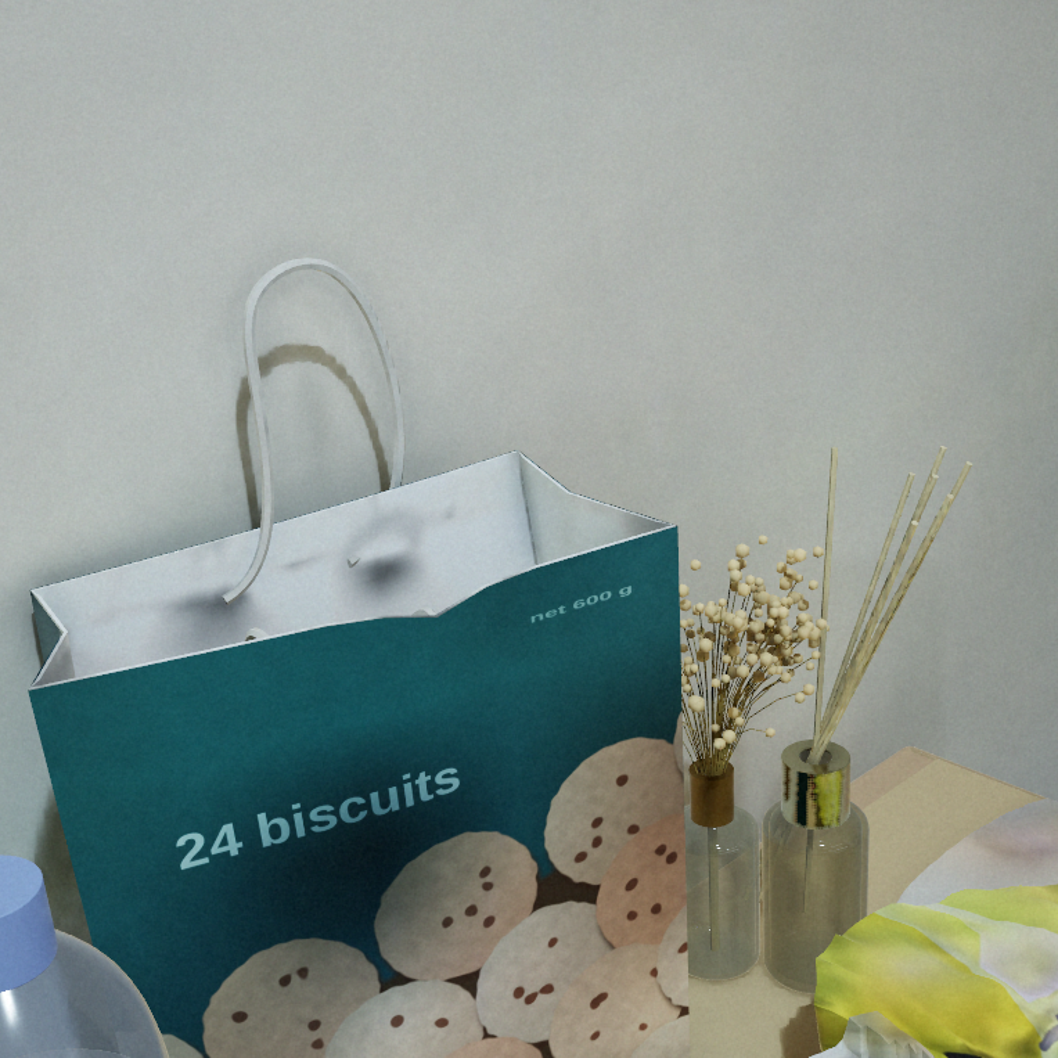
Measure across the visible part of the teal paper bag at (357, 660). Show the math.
Real span ≈ 22.2 cm
Edge pixels: (41, 668), (681, 653)
Apparent span = √((681 - 41)² + (668 - 653)²) = 640 px
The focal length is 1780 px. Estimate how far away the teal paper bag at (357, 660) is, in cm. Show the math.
Depth = focal length · real span / apparent span = 1780 · 22.2 / 640 = 61.7 cm
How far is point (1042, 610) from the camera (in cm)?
113.9
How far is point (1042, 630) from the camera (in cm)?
114.5
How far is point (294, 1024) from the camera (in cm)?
61.3
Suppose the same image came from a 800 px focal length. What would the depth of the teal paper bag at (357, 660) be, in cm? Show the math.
Depth = focal length · real span / apparent span = 800 · 22.2 / 640 = 27.8 cm
